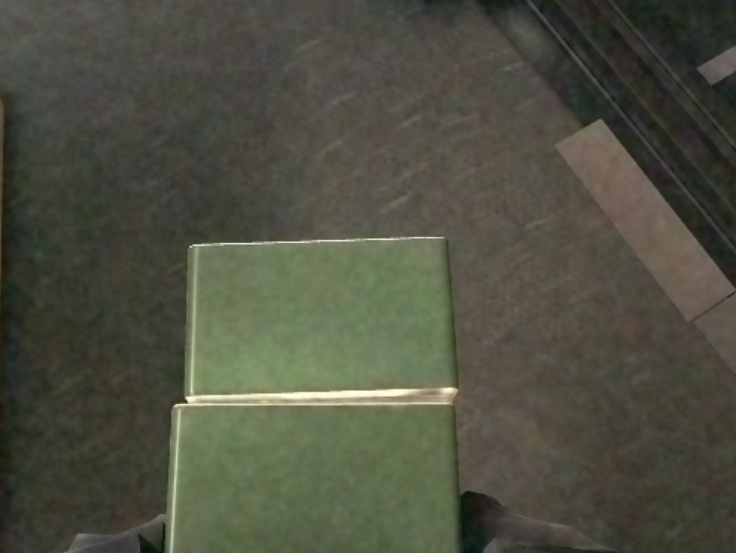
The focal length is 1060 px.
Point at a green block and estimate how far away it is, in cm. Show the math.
Position in the image: (304, 529)
Opposite edges: (168, 494), (460, 494)
Apparent size = 460 - 168 = 292 px
True size ≈ 3.6 cm
Distance = focal length · true size / apparent size = 1060 · 3.6 / 292 = 13.1 cm
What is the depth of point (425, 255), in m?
0.143
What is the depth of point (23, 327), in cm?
27.8
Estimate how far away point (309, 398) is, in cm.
13.7
